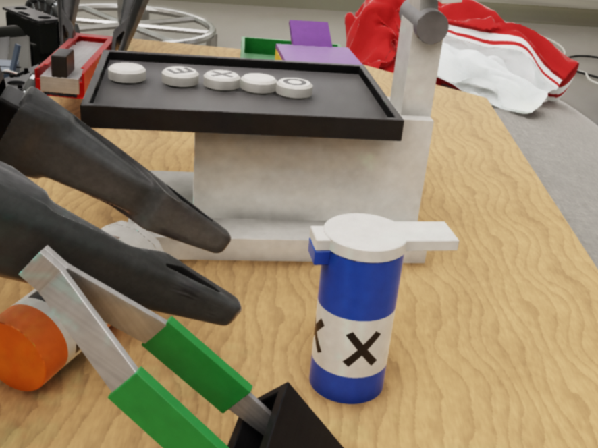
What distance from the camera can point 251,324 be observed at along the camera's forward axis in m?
0.30

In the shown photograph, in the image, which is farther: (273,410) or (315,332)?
(315,332)

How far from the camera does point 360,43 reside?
758 mm

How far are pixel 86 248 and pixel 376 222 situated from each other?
0.312 feet

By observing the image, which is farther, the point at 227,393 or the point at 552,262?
the point at 552,262

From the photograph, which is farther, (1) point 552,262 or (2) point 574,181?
(2) point 574,181

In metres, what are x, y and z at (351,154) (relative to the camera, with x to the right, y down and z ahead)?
(0.023, -0.031, 0.350)

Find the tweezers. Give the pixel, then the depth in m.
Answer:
[88, 317], 0.178 m

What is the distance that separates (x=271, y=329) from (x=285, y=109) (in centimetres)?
9.3

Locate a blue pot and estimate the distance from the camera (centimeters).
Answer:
(358, 370), 25.6 centimeters

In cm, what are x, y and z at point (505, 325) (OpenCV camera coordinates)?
(8.3, 4.1, 31.5)

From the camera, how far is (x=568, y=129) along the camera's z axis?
0.68 meters

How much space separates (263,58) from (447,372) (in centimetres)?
43.3

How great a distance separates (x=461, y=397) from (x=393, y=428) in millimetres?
32

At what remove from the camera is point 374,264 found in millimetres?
239

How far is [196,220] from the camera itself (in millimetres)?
262

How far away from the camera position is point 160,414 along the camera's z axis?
6.97 inches

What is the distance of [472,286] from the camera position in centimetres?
34.3

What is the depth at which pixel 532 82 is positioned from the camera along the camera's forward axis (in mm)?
733
